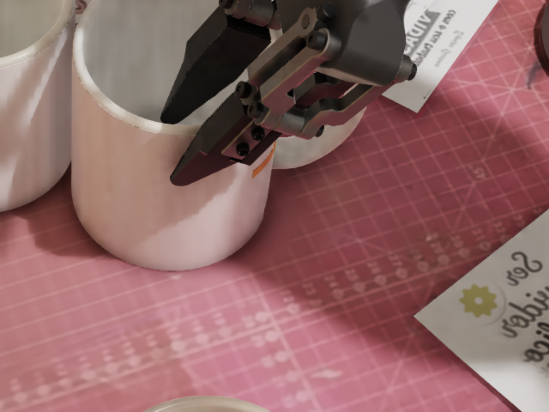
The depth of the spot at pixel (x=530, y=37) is 89.7 cm.
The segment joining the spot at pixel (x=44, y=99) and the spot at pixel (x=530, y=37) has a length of 25.3 cm.
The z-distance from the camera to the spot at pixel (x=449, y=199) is 83.8 cm.
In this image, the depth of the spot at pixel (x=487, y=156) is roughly 85.4 cm.
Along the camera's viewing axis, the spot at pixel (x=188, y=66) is 72.9 cm out.
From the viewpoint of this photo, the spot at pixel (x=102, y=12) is 76.5 cm away.
